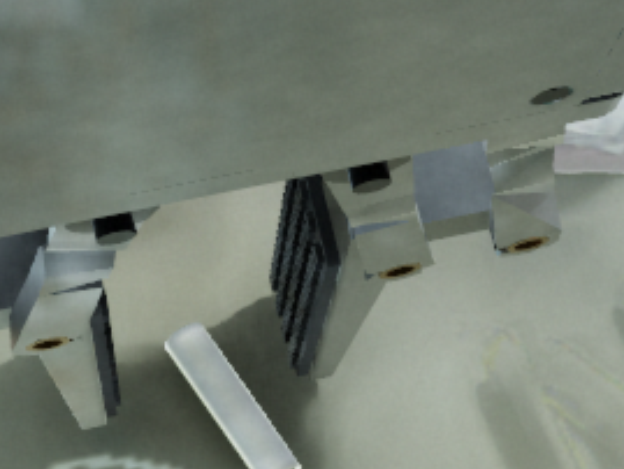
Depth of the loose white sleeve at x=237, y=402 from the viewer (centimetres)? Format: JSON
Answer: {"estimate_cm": 34.4}
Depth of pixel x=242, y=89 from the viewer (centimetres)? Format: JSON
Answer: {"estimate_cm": 17.0}
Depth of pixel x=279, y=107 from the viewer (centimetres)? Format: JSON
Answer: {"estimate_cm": 17.7}
